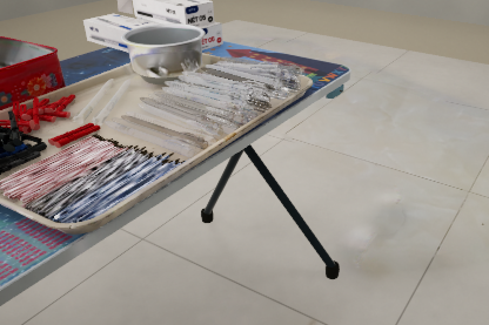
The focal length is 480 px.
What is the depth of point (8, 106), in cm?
58.2
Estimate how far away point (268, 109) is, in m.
0.573
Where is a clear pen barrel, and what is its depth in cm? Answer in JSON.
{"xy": [205, 121], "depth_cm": 53.5}
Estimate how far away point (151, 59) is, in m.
0.644
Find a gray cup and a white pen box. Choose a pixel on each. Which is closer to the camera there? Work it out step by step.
Gray cup: pixel (151, 61), depth ≈ 64.6 cm
White pen box: pixel (147, 0), depth ≈ 84.1 cm
Compare the depths: 64.6 < 84.1
Closer to the camera: gray cup
